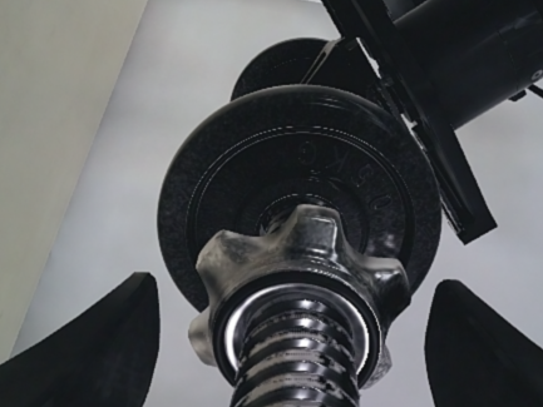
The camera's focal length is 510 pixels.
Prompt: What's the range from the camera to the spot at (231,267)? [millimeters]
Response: approximately 114 mm

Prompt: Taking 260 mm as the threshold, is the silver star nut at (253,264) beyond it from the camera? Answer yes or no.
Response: no

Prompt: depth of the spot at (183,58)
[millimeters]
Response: approximately 813 mm

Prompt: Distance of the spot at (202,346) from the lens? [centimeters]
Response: approximately 12.4 cm

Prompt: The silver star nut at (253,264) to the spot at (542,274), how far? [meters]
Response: approximately 0.694 m

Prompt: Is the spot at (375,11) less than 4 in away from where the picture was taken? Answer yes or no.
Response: no

